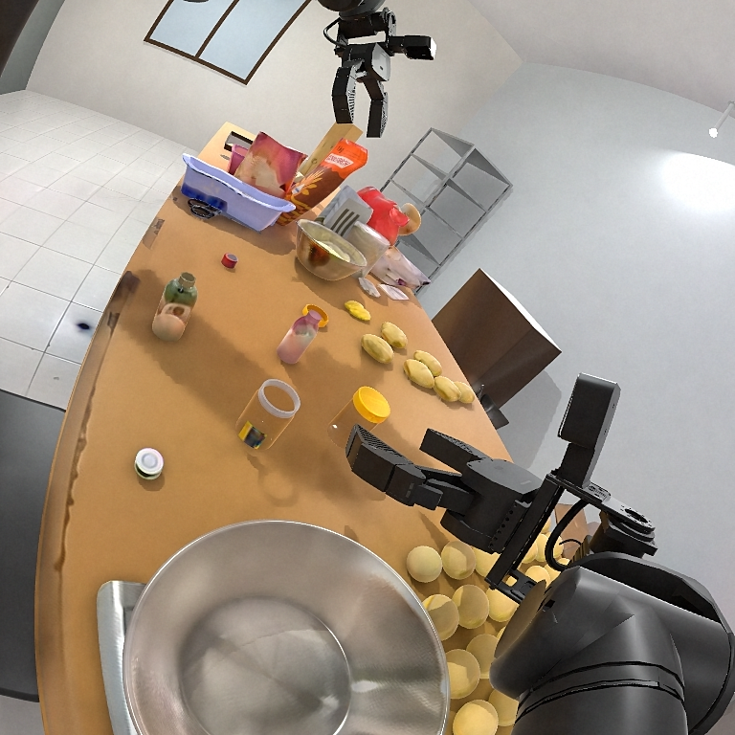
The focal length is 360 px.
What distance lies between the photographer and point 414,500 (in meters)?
0.25

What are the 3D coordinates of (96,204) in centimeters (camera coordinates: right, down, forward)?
(-159.1, -95.7, 152.4)

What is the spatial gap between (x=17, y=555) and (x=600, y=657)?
0.72 meters

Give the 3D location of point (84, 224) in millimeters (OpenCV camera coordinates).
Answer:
(-1484, -751, 1363)

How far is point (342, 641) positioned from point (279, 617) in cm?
5.1

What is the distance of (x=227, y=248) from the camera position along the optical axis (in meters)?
0.57

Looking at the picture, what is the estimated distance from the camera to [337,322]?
2.061ft

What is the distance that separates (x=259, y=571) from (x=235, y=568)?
0.02 meters

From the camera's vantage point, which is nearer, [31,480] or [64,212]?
[31,480]

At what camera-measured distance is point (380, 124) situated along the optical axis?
0.54 m

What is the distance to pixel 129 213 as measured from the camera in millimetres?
1683

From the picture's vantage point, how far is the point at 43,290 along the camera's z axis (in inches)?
38.62

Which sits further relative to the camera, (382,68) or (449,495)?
(382,68)

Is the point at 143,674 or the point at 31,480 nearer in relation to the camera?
the point at 143,674

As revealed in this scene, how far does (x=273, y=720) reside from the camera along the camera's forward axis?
13.9 cm

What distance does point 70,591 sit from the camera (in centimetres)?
13.8

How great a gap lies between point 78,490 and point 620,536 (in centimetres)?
36.7
